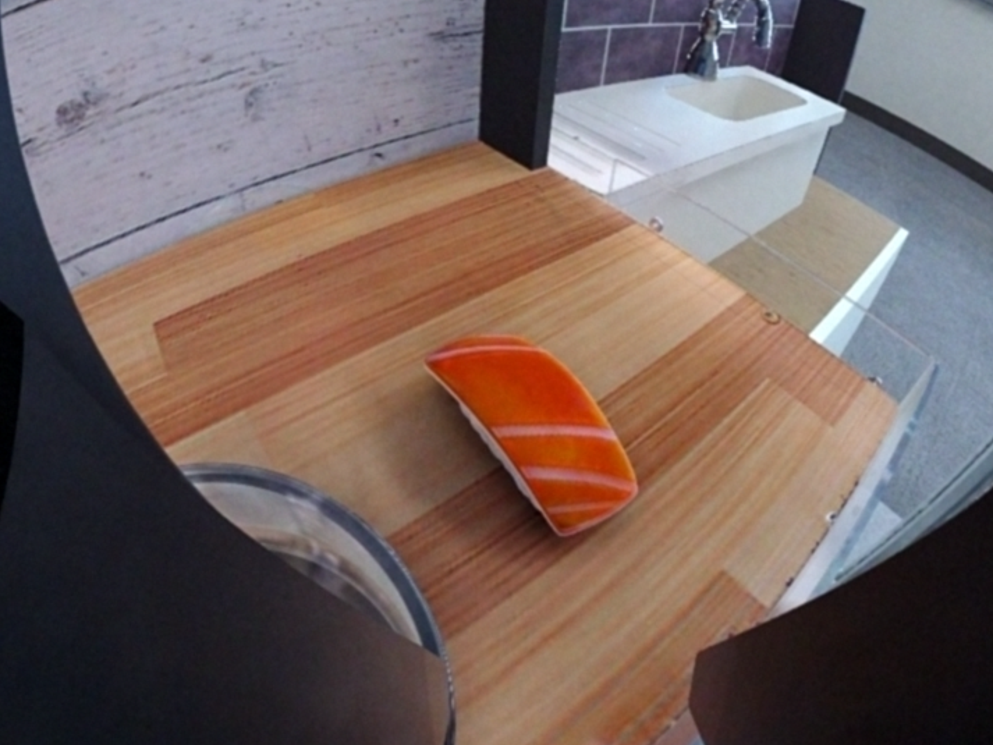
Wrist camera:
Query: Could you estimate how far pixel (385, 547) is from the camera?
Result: ~3.7in
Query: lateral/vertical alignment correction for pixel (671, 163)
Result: 3.0in right and 5.6in up
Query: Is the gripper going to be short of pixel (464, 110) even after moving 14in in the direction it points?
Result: No
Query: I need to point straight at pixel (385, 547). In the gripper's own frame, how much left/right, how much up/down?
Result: 1.3in left and 0.5in up
